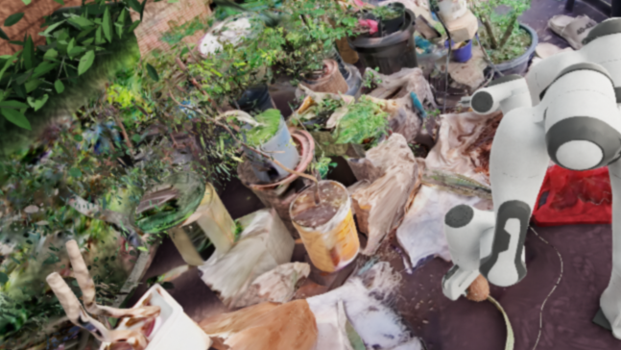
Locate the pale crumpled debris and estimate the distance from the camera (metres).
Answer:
[293,273], 1.533 metres

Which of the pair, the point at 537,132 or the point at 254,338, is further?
the point at 254,338

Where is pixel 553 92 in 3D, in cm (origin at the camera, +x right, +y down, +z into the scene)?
(43.3, -14.6, 86.7)

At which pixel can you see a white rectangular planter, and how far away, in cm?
[157,322], 141.8 cm

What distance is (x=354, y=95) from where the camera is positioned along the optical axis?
1.830m

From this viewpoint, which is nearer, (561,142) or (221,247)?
(561,142)

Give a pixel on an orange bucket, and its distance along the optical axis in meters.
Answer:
[332,221], 1.414 meters

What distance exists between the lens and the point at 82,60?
1543 mm

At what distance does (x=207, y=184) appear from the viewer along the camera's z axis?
149.5cm

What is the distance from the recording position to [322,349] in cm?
135.5

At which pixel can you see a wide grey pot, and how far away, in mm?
(497, 39), 1857 mm

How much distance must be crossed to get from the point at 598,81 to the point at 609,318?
0.672 meters

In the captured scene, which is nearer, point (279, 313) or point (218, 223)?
point (279, 313)

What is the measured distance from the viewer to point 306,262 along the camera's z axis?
160.9 centimetres

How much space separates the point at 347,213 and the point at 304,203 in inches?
5.73

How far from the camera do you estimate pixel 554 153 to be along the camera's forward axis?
31.78 inches

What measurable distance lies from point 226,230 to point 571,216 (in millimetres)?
1017

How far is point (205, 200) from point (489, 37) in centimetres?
122.1

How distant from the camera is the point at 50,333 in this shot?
4.581 feet

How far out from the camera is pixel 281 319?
4.373ft

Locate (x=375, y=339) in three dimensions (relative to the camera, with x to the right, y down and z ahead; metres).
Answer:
(0.181, 0.456, 1.355)
